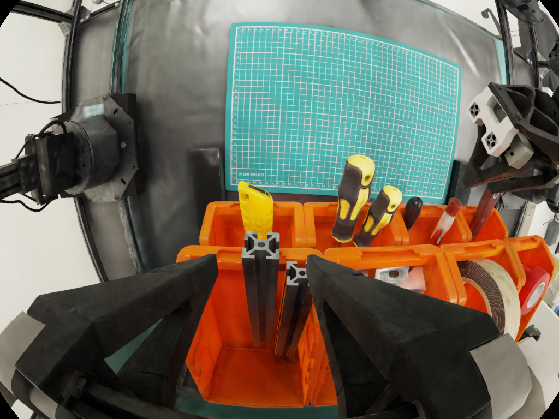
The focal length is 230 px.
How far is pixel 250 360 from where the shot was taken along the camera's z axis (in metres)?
0.218

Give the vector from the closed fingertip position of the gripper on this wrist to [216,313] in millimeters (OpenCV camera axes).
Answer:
(-57, 81, 113)

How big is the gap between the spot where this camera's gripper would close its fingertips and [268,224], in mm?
137

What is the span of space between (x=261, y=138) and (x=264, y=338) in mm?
296

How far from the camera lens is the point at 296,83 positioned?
0.333m

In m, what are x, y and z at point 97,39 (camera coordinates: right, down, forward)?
(-0.384, -0.359, 0.280)

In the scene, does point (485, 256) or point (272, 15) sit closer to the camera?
point (485, 256)

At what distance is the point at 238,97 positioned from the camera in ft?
1.122

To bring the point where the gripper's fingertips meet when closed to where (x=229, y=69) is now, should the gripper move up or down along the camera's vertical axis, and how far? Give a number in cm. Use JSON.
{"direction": "up", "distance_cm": 25.7}

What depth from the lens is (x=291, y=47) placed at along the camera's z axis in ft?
1.015

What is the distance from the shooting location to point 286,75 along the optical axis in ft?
1.077

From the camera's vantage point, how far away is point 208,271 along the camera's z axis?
0.316 feet

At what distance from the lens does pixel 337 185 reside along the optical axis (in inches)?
15.65

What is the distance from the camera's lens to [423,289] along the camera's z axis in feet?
0.511

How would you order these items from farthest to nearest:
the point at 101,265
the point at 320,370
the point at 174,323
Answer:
the point at 101,265 > the point at 320,370 > the point at 174,323

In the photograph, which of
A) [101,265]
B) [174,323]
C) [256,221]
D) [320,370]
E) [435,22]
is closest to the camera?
[174,323]

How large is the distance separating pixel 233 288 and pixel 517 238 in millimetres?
324

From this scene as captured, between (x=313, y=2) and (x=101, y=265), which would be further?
(x=101, y=265)

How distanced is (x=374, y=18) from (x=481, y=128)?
1.014 ft

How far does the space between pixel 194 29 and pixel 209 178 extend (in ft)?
0.897

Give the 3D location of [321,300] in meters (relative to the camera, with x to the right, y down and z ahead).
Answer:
(0.016, 0.034, 0.081)

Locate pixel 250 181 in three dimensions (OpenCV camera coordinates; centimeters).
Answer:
(-5.1, -4.9, 39.5)

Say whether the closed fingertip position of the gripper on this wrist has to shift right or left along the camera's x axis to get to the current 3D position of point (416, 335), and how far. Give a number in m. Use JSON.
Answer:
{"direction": "right", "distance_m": 0.033}

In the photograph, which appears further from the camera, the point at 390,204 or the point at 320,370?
the point at 390,204

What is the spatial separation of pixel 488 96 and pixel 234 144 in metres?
0.352

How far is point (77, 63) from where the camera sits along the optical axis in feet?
0.963

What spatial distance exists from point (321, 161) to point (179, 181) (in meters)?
0.258
